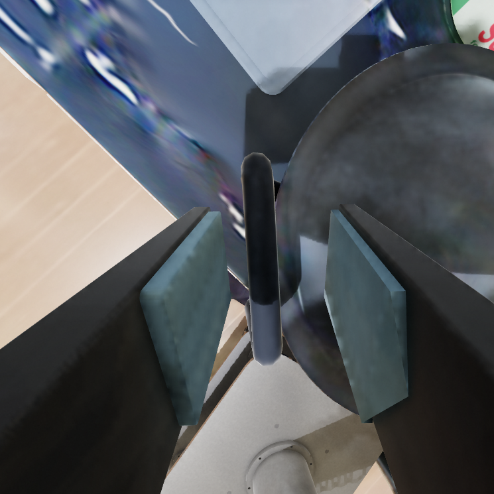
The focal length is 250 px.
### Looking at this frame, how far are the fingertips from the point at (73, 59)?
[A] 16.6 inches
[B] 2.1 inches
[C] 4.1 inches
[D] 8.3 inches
D

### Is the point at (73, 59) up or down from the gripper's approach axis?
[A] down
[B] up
B

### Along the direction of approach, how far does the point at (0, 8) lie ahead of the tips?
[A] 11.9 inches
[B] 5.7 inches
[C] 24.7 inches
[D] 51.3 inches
B

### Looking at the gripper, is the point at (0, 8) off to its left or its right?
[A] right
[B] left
B

